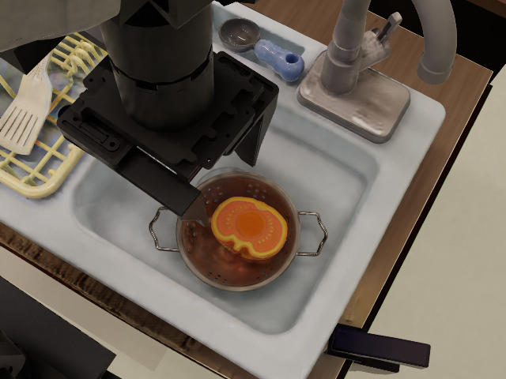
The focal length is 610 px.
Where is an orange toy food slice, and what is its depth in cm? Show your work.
Location: (243, 234)
Edge pixels: (215, 210), (283, 245)
Size in the image = sqrt((283 - 215)**2 + (245 - 210)**2) = 76 px
Physical size ~ 6.3 cm
Depth = focal length * physical size / size in the image = 610 * 6.3 / 76 = 50.6 cm
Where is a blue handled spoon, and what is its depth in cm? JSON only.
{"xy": [230, 35], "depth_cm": 53.9}
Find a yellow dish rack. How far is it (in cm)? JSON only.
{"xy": [12, 182], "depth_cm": 47.2}
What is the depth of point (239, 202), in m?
0.500
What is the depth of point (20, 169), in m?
0.541
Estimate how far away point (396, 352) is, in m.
0.491
